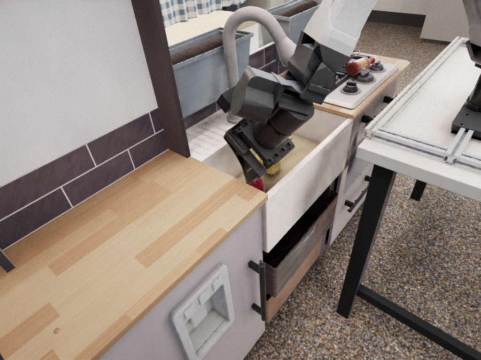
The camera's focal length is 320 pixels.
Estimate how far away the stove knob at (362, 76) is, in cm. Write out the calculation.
Real size: about 4.7 cm
Opposite edges: (355, 79), (372, 74)
Size in pixels = sqrt((372 - 355)^2 + (79 - 74)^2) = 18 px
Distance from the camera = focal length * real size / size in pixels = 320 * 4.7 / 18 = 83.6 cm
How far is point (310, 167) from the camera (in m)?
0.636
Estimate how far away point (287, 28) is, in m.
0.798
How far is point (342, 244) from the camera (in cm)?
109.2
